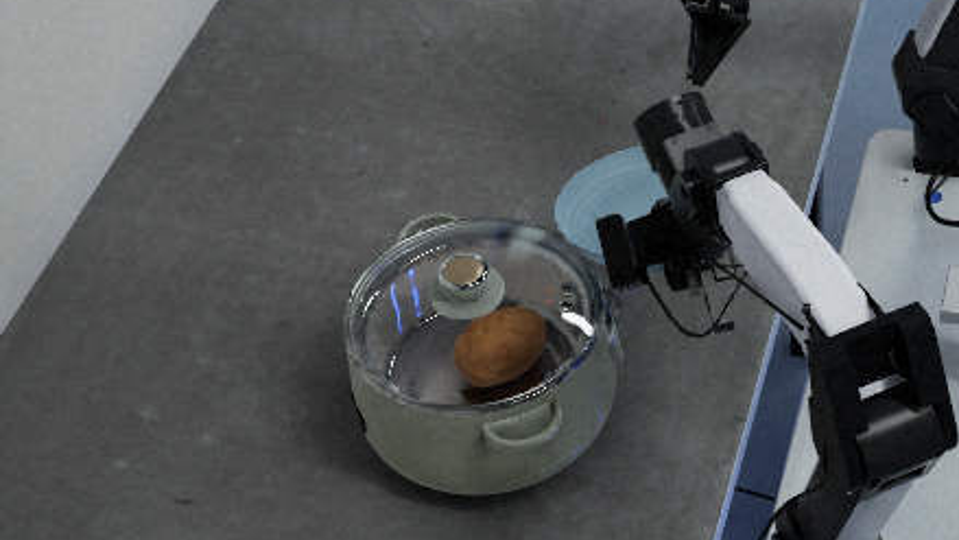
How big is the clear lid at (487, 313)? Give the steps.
True span ≈ 23.4 cm
Edges: (345, 313), (600, 313)
Apparent span = 600 - 345 = 255 px
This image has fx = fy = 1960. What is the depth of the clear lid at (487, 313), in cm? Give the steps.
Depth = focal length × true span / apparent span = 1960 × 23.4 / 255 = 179.9 cm
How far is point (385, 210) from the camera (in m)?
2.09
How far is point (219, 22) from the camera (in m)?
2.35
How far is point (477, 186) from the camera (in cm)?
210.5
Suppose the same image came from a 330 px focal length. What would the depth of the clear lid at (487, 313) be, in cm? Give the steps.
Depth = focal length × true span / apparent span = 330 × 23.4 / 255 = 30.3 cm
